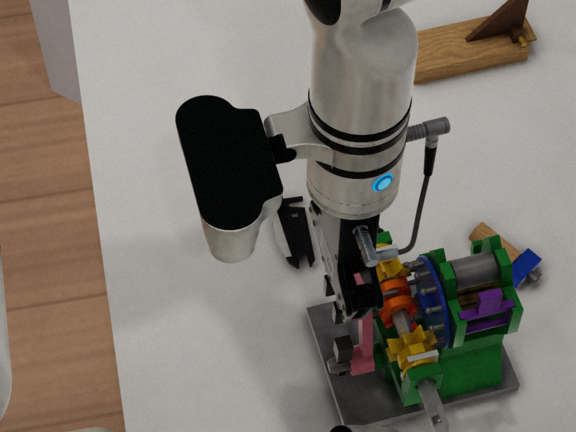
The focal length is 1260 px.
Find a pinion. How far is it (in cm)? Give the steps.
Position in the image: (423, 344)
Edge pixels: (389, 360), (435, 336)
Size in pixels = √((435 - 389)² + (360 - 336)²) = 52 px
Real size ≈ 3.7 cm
Depth = focal length · real size / size in pixels = 1260 · 3.7 / 52 = 89.7 cm
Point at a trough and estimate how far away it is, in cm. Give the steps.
Position in the image: (509, 31)
Edge pixels: (466, 20), (477, 70)
Size in pixels = √((477 - 466)² + (70 - 20)²) = 51 px
Real size ≈ 5.0 cm
Depth = focal length · real size / size in pixels = 1260 · 5.0 / 51 = 123.5 cm
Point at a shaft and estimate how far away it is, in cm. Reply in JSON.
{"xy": [436, 406], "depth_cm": 87.5}
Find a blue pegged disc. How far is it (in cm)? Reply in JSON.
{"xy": [431, 308], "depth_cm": 89.4}
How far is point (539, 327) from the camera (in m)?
1.03
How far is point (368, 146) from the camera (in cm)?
69.9
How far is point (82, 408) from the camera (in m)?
1.80
